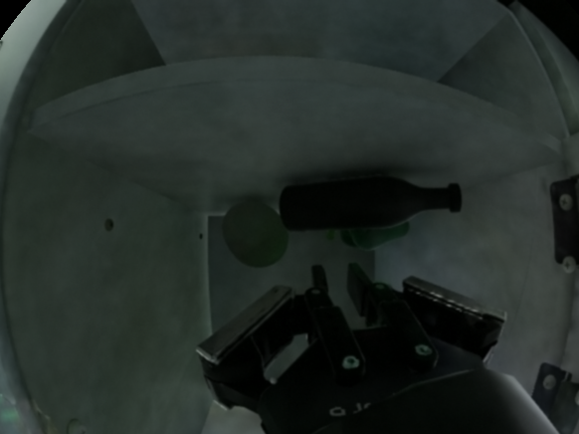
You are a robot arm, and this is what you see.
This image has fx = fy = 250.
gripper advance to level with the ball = 1.4 inches.
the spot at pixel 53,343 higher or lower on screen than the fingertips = Lower.
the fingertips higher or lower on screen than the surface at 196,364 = Higher.
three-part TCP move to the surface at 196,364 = Left: 5.4 inches, down: 5.0 inches and forward: 1.4 inches.
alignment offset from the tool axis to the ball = Left: 1.9 inches and up: 0.8 inches.
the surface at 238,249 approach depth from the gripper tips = 1.5 inches.
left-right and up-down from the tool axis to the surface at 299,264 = Left: 0.6 inches and down: 2.1 inches.
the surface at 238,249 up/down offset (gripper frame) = Up: 0.3 inches.
